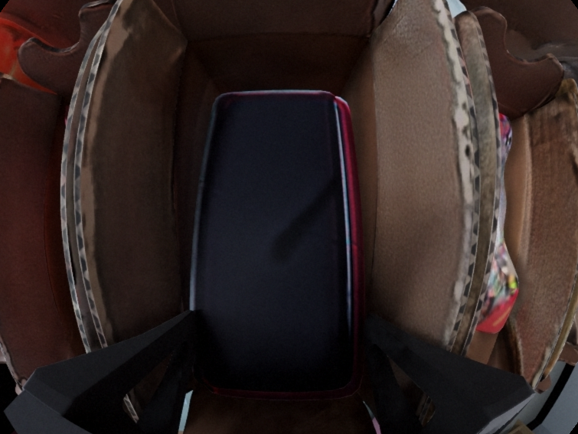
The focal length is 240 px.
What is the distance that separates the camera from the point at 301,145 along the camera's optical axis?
12.7 cm

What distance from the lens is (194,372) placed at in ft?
0.311

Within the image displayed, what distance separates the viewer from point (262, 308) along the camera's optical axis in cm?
10.4

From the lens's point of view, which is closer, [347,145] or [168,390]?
[168,390]

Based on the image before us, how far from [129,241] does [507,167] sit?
0.835 feet

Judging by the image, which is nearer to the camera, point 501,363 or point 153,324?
point 153,324

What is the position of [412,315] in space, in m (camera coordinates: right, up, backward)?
(0.050, -0.040, -0.085)

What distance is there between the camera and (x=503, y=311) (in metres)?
0.114

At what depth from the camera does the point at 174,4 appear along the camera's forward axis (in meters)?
0.072

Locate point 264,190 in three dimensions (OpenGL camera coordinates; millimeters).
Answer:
(-12, 13, -119)

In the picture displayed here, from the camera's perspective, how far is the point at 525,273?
0.113m

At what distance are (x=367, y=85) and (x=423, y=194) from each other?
0.253 ft

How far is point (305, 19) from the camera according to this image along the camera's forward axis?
9.5 centimetres

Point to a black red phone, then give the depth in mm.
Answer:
(254, 223), 115 mm

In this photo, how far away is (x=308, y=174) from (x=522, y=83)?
0.163 meters

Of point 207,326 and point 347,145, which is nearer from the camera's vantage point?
point 207,326

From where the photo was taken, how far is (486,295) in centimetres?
12.5

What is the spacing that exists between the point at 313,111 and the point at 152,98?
0.088 meters
